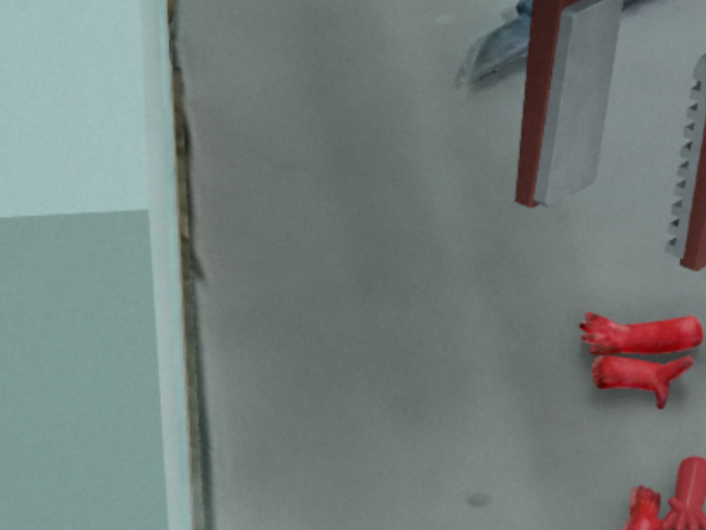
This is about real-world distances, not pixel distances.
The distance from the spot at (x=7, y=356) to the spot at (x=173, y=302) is 23 cm.
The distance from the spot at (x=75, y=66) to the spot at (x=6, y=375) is 3 cm.
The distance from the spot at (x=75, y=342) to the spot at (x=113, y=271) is 1 cm.
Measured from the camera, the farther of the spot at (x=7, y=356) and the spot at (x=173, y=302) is the spot at (x=173, y=302).
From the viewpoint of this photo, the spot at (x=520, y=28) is 133 cm away.
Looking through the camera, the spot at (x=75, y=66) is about 60 cm away.
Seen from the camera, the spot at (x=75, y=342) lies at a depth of 59 cm.
